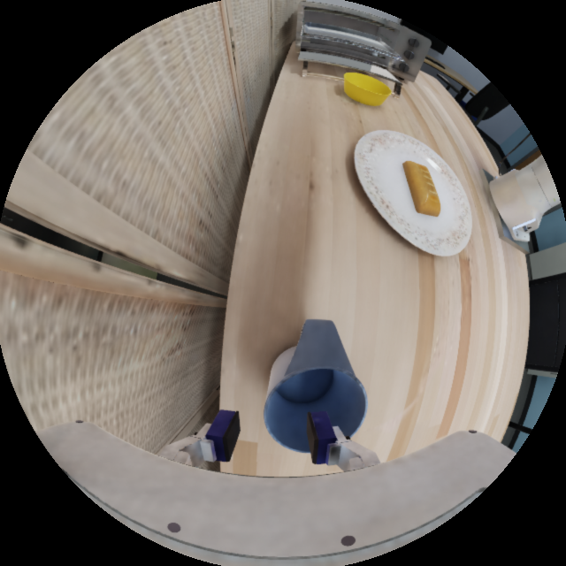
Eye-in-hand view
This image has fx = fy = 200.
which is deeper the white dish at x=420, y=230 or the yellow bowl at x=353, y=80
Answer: yellow bowl
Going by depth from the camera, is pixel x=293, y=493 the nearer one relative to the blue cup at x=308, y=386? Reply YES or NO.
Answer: YES
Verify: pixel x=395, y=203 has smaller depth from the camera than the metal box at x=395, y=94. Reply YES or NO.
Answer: YES
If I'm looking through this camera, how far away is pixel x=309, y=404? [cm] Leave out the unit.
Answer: 20.6
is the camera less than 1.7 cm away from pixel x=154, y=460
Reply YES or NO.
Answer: NO
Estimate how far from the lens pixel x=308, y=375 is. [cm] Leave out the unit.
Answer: 21.7
